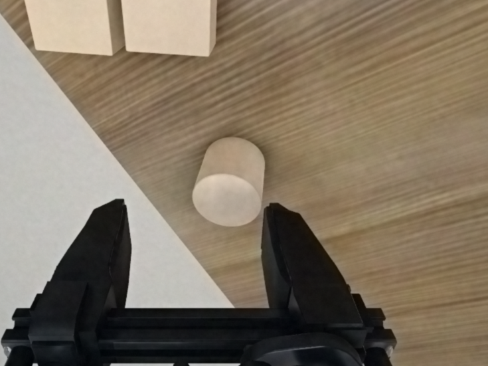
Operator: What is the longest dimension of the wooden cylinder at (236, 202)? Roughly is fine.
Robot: The real-world length of the wooden cylinder at (236, 202) comes to approximately 4 cm.
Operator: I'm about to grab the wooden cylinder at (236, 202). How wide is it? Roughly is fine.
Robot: Width-wise, the wooden cylinder at (236, 202) comes in at 3 cm.
